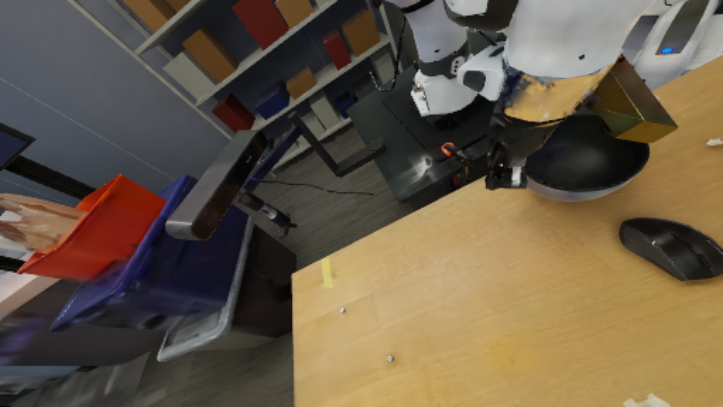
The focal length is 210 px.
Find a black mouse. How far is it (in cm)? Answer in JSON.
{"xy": [682, 242], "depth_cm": 29.4}
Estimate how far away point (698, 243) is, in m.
0.287
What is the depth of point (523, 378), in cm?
31.6
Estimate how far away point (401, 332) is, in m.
0.419
